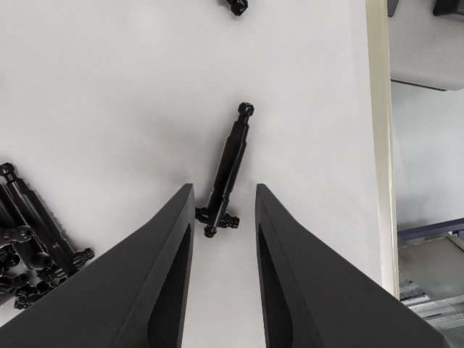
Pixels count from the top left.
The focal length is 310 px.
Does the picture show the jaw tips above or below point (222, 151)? In the picture, the jaw tips are below point (222, 151).
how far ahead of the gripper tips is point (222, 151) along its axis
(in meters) 0.010 m along the approach axis.
